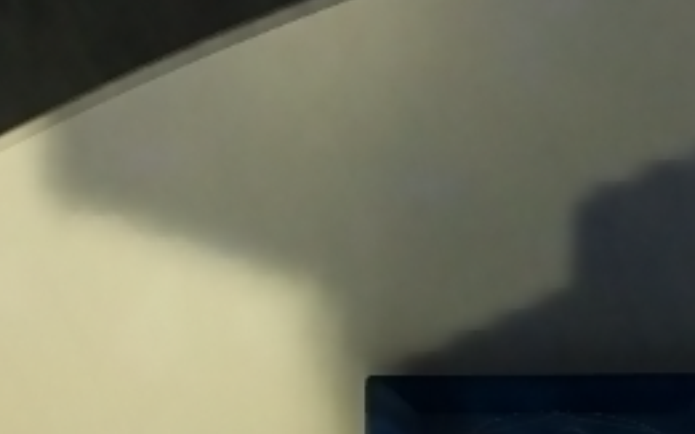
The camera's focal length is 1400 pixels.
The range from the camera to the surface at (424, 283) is 8.2 in.
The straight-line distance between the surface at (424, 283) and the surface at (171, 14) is 29.6 in.
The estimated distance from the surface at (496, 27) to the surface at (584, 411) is 2.2 in.
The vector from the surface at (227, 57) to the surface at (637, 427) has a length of 3.1 in.
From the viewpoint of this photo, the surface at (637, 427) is 7.4 in away.
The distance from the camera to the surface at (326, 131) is 8.1 in.
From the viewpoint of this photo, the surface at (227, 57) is 8.0 in away.
